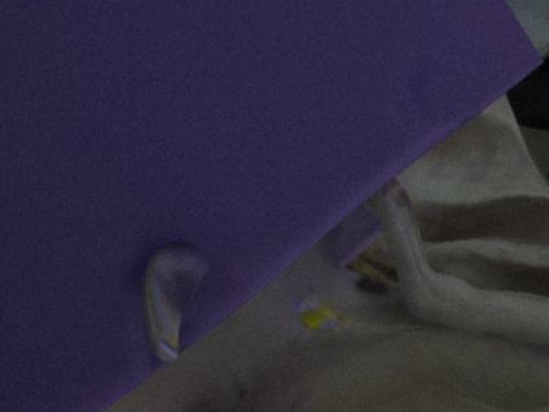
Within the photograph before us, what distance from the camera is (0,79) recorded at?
0.46 meters

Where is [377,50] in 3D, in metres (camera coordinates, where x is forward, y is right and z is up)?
(0.595, 0.029, 0.044)

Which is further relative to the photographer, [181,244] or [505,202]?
[505,202]

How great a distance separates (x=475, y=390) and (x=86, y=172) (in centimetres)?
23.0

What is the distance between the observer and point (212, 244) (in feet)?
1.62

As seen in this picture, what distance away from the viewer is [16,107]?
1.519 ft

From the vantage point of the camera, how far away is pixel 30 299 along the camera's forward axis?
437 millimetres

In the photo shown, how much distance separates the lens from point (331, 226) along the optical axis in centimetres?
53.6

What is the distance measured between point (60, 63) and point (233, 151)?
0.06m

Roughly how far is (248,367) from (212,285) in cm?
16.5

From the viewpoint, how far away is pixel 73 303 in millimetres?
447

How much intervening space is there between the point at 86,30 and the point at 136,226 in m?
0.05

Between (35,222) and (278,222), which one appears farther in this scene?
(278,222)

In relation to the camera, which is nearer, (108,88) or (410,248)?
(108,88)

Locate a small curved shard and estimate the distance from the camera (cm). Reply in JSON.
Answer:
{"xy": [166, 300], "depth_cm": 46.4}

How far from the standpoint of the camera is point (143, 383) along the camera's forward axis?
61.2cm

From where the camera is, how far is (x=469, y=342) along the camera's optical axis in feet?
2.21

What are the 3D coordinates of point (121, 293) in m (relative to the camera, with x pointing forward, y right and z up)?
(0.461, -0.033, -0.019)
